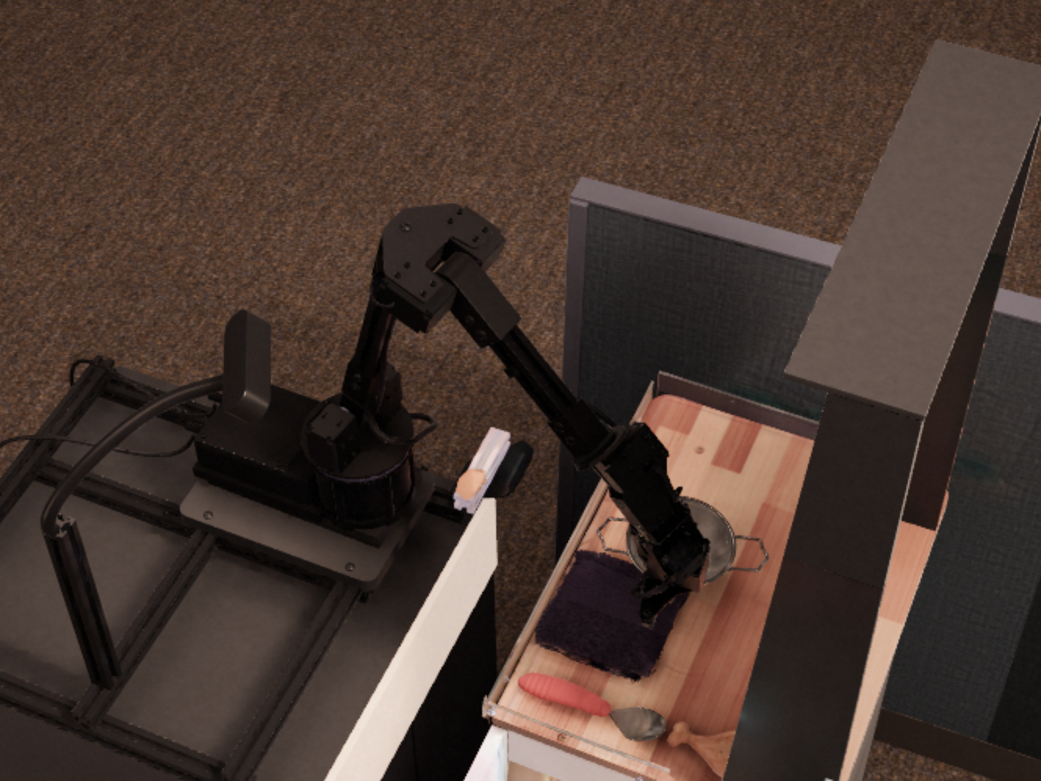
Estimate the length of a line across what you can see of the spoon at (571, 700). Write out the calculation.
Actual size ≈ 12.9 cm
Opposite edges: (518, 682), (663, 732)
Apparent size = sqrt((663 - 518)^2 + (732 - 682)^2) = 153 px
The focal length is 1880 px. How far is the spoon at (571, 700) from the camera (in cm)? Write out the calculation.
Depth = focal length * actual size / apparent size = 1880 * 12.9 / 153 = 158.5 cm
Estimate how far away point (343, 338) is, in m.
2.583
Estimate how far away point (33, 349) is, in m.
2.580
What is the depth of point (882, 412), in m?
1.112
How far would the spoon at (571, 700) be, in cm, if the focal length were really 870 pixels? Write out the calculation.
Depth = focal length * actual size / apparent size = 870 * 12.9 / 153 = 73.4 cm
